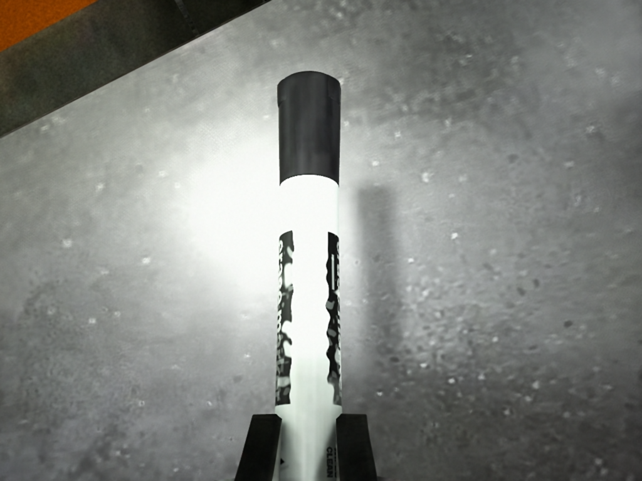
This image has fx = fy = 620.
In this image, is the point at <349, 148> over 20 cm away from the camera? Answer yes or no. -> yes
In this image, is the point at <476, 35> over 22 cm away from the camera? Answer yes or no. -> yes
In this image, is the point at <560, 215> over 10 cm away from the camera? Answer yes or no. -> yes
